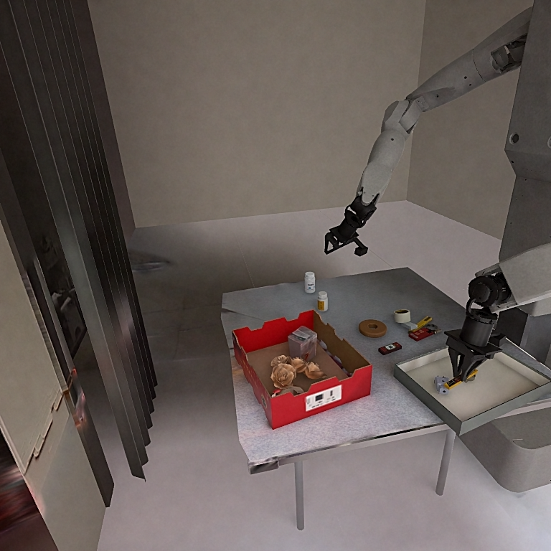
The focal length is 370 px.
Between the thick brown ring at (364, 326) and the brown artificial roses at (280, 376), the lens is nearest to the brown artificial roses.
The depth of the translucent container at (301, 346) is 39.1 inches.
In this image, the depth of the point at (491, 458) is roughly 47.7 inches.
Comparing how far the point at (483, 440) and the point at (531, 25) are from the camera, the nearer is the point at (531, 25).
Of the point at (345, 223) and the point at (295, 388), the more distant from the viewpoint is the point at (345, 223).
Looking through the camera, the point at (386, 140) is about 50.0 inches away.
